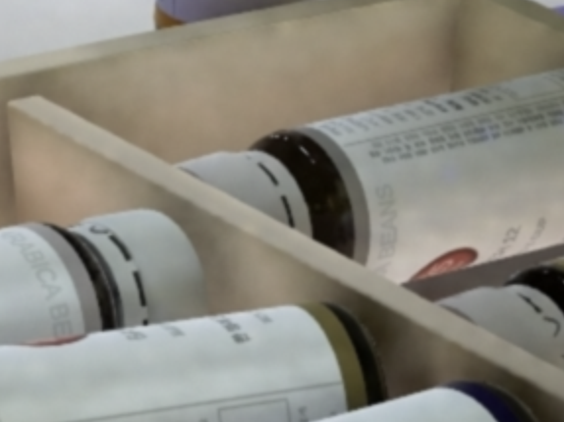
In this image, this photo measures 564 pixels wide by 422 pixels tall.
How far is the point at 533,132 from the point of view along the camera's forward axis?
0.632m

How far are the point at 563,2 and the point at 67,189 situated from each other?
0.167 meters

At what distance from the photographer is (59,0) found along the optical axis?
0.744 meters

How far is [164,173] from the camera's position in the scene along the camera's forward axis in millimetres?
598

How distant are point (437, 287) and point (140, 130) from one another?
47 millimetres

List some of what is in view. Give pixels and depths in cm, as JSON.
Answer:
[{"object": "grey banded white vial", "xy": [405, 175], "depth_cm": 61.7}]

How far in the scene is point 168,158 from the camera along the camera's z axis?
645mm

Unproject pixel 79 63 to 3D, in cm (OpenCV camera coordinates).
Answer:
(-2.8, -2.0, 63.0)

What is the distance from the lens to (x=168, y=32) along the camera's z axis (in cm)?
64.4

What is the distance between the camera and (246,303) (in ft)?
1.929

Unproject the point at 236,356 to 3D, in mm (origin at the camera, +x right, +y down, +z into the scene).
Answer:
(-5, 17, 548)

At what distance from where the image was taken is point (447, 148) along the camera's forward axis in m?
0.623

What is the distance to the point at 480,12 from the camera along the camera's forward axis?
0.671 meters

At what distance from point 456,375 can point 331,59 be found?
0.114m
